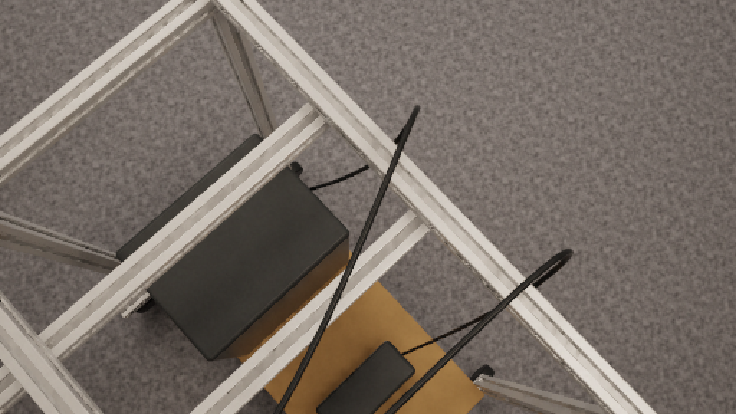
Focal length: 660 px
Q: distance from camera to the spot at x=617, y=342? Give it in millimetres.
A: 1059
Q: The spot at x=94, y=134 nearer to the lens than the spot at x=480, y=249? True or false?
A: false
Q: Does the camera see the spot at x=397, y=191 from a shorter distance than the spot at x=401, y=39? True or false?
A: true
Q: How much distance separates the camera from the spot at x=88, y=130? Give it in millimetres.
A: 1100
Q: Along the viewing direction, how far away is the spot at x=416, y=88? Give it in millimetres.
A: 1132
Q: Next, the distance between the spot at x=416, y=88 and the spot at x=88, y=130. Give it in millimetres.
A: 554
